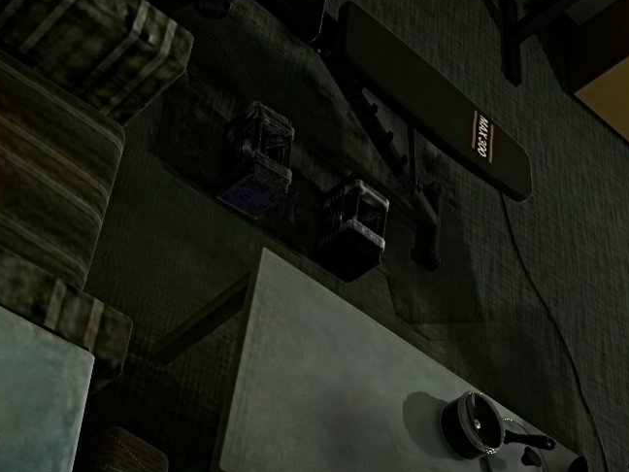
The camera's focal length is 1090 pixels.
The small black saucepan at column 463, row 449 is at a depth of 247 centimeters.
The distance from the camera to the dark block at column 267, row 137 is 316 centimeters.
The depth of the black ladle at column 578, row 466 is 277 centimeters.
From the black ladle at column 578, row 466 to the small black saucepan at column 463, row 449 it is 46 centimeters.
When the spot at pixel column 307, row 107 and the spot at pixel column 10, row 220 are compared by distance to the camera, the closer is the spot at pixel column 10, row 220.
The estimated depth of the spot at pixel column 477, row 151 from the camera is 335 centimeters.
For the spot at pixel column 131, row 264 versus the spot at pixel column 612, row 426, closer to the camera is the spot at pixel column 131, row 264.
